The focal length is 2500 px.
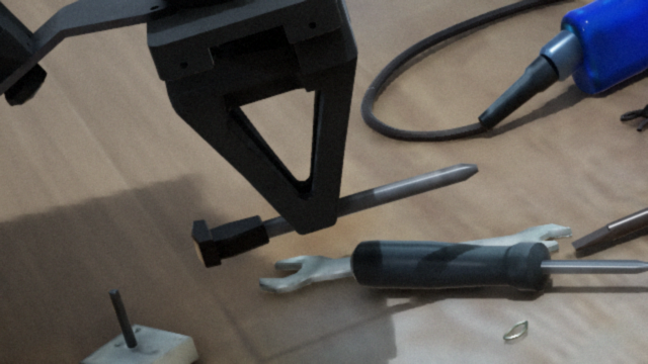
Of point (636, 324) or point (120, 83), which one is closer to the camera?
point (636, 324)

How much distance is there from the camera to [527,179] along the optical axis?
39.98 inches

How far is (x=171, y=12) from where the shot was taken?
2.819 ft

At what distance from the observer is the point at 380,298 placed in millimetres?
951

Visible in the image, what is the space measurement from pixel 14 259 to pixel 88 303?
0.079 metres

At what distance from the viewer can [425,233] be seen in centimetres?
99.5

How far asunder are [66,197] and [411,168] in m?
0.176

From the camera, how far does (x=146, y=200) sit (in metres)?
1.111

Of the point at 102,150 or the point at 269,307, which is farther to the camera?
the point at 102,150

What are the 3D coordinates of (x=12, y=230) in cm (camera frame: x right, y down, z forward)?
(-14.0, 2.2, 112.4)

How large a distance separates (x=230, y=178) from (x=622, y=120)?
18.0 cm

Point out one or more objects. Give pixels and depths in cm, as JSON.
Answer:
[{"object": "small black twisted scrap", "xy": [630, 116], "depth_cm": 103.6}, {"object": "screwdriver", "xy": [417, 259], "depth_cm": 93.6}, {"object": "open end wrench", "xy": [320, 269], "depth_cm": 98.1}, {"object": "tufting gun", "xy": [612, 52], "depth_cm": 106.7}]

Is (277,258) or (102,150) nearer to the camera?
(277,258)

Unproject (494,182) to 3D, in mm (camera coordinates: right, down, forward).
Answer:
(70, 0, 1022)

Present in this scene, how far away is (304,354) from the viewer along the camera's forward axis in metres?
0.926

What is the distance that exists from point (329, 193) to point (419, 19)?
1.110ft

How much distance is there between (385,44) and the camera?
47.65 inches

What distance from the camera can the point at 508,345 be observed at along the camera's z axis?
88.7cm
